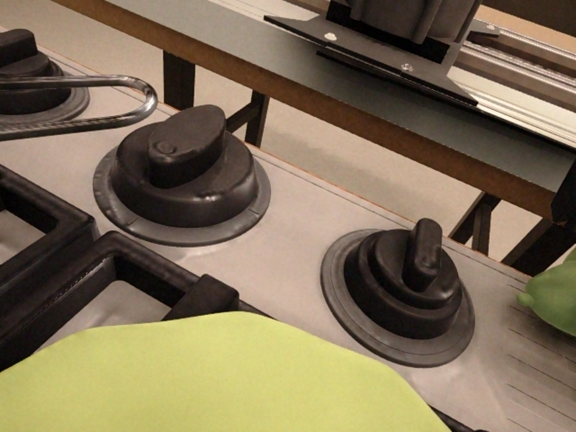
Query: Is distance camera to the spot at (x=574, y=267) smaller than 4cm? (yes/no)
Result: no
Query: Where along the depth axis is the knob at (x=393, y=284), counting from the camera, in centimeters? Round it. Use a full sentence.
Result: Along the camera's viewing axis, the knob at (x=393, y=284) is 10cm out.
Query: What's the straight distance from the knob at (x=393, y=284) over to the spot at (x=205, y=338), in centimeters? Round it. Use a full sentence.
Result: Between the knob at (x=393, y=284) and the spot at (x=205, y=338), the distance is 6cm.
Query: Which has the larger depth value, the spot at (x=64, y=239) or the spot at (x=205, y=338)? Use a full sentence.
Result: Comparing how far the spot at (x=64, y=239) and the spot at (x=205, y=338) are from the camera, the farther is the spot at (x=64, y=239).
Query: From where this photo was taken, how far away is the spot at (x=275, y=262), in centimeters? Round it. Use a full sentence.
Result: Looking through the camera, the spot at (x=275, y=262) is about 12cm away.
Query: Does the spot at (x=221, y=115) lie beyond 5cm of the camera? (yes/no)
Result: yes
